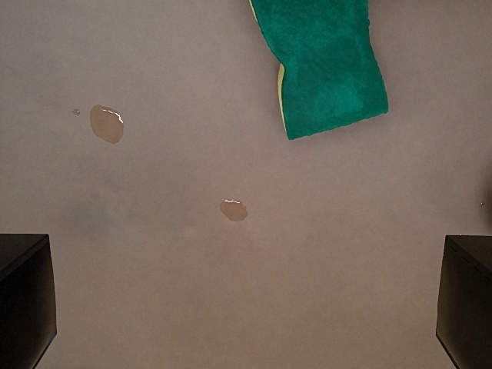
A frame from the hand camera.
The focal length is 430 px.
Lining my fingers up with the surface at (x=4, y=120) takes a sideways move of seventeen centimetres to the left.
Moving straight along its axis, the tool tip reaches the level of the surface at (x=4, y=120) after twenty-three centimetres.
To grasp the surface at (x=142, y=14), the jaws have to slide left.
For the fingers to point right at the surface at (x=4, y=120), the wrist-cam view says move up.
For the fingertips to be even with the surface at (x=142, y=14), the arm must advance twenty-one centimetres.
